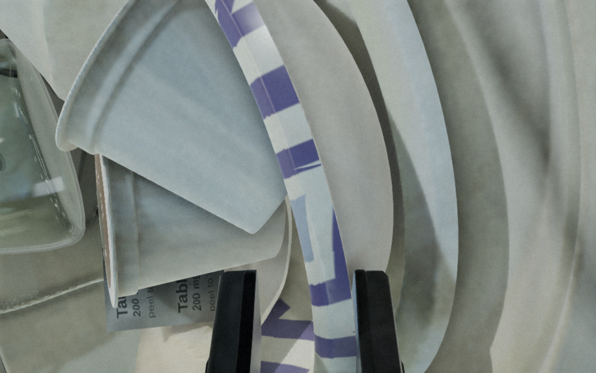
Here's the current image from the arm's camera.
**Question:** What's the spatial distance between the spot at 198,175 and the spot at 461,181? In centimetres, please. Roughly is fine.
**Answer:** 5 cm

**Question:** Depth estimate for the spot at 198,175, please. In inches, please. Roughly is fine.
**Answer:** 5 in

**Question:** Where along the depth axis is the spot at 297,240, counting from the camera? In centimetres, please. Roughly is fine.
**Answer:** 19 cm

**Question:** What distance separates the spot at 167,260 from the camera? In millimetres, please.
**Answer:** 156 mm

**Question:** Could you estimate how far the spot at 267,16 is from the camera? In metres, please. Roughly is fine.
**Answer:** 0.12 m

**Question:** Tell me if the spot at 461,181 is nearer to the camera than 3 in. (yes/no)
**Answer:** no

